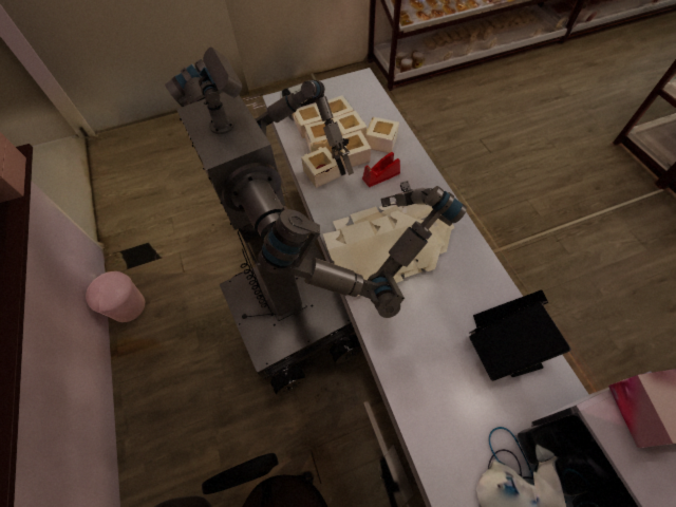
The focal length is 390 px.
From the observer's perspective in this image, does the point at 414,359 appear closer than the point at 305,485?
Yes

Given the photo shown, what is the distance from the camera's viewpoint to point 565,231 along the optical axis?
8.738 feet

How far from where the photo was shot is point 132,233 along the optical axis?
277.6 cm

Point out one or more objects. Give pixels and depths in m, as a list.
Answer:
- black tablet [513, 331]: 1.253 m
- pink rounded cylinder [118, 296]: 2.235 m
- cream box [315, 158]: 1.802 m
- red tape dispenser [385, 166]: 1.841 m

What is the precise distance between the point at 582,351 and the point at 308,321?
1.58m

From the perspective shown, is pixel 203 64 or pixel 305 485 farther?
pixel 305 485

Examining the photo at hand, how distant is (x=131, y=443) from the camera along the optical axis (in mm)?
2084

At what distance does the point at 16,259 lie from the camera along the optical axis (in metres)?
1.50

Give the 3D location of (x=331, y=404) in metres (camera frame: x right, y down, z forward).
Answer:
(-0.038, 0.823, 2.150)

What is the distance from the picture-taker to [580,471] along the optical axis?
1.12m

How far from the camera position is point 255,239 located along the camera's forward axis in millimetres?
1432

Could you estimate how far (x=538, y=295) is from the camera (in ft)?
4.48

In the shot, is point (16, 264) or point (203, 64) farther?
point (16, 264)

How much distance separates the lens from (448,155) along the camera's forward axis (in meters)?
3.05

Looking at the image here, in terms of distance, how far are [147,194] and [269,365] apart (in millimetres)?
1792

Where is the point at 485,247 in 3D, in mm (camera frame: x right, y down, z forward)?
(612, -24, 1634)

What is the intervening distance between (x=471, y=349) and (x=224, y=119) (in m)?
1.12

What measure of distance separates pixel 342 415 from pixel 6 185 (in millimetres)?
1859
